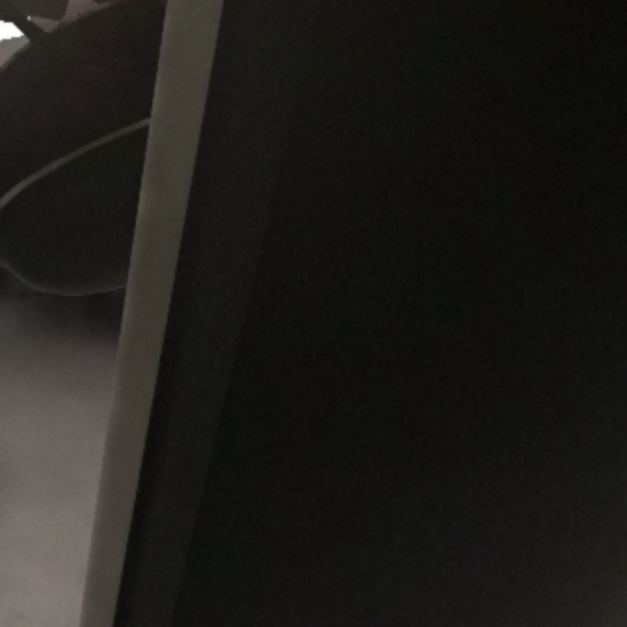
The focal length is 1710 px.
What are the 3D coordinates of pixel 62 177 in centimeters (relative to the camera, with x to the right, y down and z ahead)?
(-7.6, -4.1, 51.2)

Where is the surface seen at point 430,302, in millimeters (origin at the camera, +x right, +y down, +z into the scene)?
(21, -2, 303)

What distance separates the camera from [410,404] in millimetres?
331

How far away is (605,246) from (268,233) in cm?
5.6

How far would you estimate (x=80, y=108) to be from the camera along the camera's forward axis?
59.5 cm

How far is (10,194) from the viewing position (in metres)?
0.52

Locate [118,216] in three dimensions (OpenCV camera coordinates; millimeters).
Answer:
(-59, -29, 514)

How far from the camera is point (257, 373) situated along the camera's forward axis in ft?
1.06

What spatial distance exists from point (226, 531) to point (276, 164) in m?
0.13

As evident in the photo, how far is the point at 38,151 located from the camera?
59.0 centimetres

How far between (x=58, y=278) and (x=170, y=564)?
0.17 metres

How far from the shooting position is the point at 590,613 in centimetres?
40.5

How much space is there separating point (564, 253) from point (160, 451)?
93mm

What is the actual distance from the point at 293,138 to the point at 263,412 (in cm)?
8.2

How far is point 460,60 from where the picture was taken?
0.826 ft

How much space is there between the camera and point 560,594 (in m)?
0.40

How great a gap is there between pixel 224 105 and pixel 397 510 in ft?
0.45

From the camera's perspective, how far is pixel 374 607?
0.41 metres
